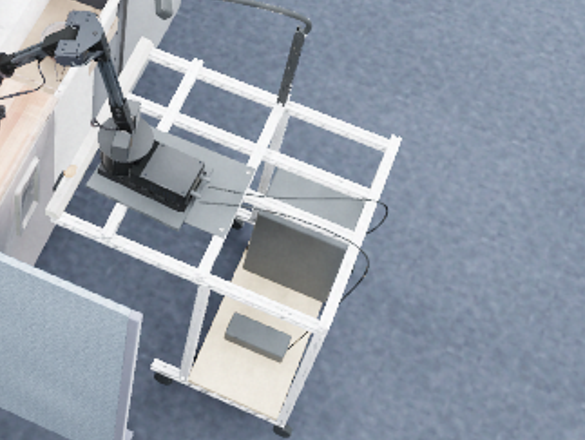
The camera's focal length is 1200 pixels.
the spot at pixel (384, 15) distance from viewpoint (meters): 3.37
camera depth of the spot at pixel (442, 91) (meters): 3.27
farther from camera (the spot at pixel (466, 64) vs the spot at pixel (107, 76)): spot at pixel (466, 64)
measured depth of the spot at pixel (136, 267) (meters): 2.86
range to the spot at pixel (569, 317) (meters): 2.99
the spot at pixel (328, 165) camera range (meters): 3.09
